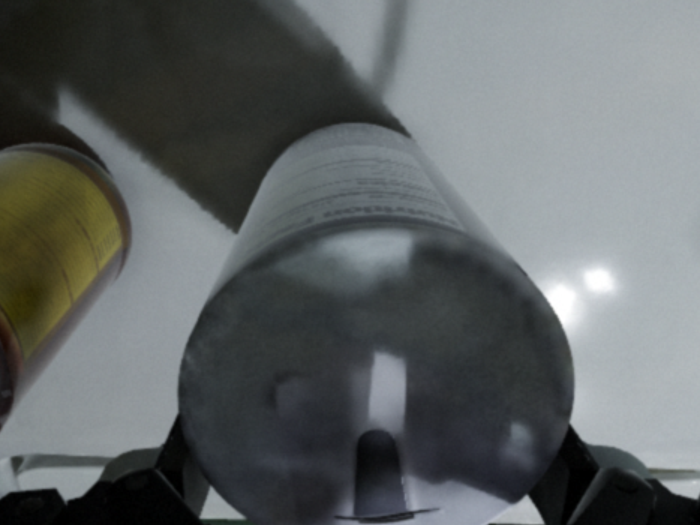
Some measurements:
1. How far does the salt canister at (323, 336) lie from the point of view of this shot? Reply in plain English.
Close to 0.116 m.
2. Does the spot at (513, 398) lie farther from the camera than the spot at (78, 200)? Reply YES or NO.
NO.
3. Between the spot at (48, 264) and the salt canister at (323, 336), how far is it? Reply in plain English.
About 0.106 m, straight-line.
